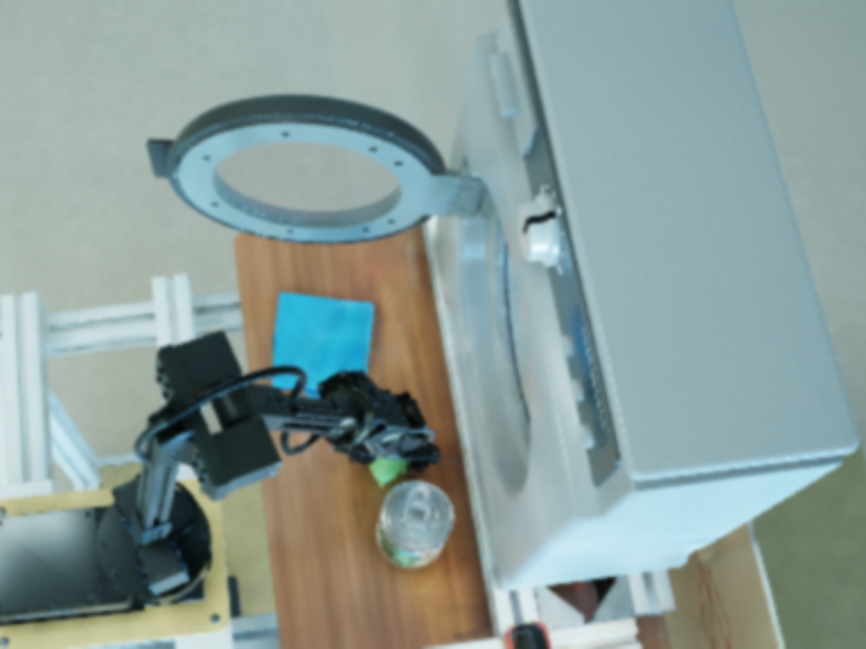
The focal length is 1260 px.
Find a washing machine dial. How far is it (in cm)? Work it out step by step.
Location: (546, 228)
Opposite edges: (538, 196), (538, 260)
Span in the image = 260 - 196 = 64 px
Physical span ≈ 4.5 cm
Distance = focal length · physical span / span in the image = 1260 · 4.5 / 64 = 88.6 cm
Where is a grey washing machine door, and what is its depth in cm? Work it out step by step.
Location: (380, 181)
Opposite edges: (151, 169), (445, 169)
Span in the image = 445 - 151 = 294 px
Physical span ≈ 26.6 cm
Distance = focal length · physical span / span in the image = 1260 · 26.6 / 294 = 114.0 cm
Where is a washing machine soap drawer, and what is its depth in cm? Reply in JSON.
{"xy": [526, 125], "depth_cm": 88.4}
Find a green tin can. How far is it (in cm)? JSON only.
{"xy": [400, 553], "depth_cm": 116.4}
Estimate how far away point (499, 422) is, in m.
1.170
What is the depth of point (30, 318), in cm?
127.4
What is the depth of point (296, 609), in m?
1.207
